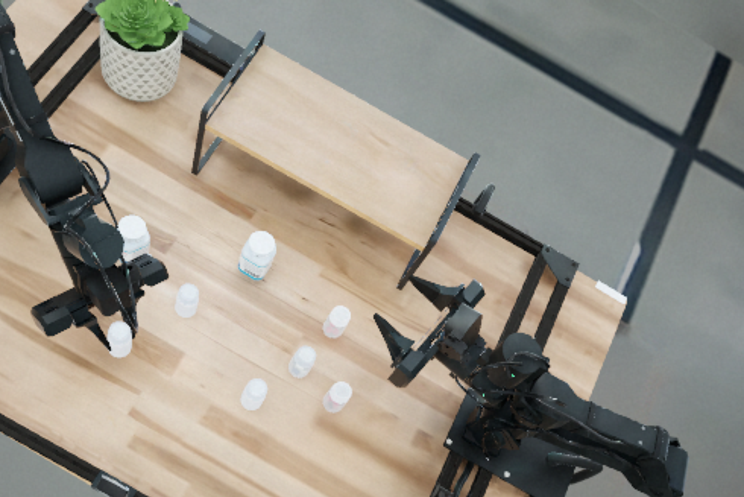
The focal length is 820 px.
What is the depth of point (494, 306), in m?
1.441
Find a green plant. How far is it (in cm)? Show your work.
Position in the image: (143, 69)
Edges: (100, 50), (180, 50)
Span in the image = 180 − 100 = 80 px
Real span ≈ 13.2 cm
Depth = focal length × real span ÷ span in the image = 820 × 13.2 ÷ 80 = 135.3 cm
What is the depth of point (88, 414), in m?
1.215
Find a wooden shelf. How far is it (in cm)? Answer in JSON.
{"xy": [419, 175], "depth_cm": 132.2}
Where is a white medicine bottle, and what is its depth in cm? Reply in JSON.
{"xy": [252, 271], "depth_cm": 132.7}
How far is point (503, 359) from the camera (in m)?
1.063
